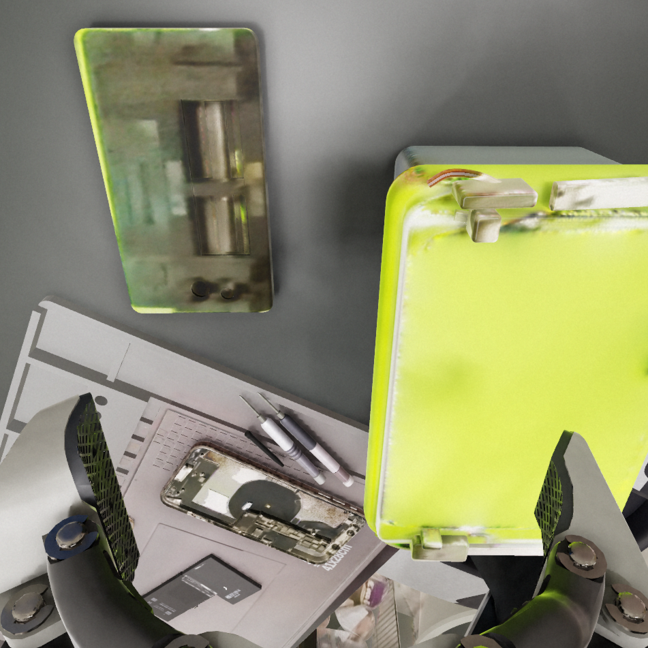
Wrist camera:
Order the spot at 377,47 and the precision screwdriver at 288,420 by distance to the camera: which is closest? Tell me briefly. Going with the spot at 377,47.
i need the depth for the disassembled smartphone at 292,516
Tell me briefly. Approximately 0.392 m.
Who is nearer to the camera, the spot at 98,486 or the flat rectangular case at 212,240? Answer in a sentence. That's the spot at 98,486.
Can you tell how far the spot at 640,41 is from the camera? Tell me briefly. Estimated at 0.226 m.
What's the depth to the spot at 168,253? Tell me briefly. Estimated at 0.271 m.
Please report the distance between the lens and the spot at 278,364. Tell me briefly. Maybe 0.325 m.
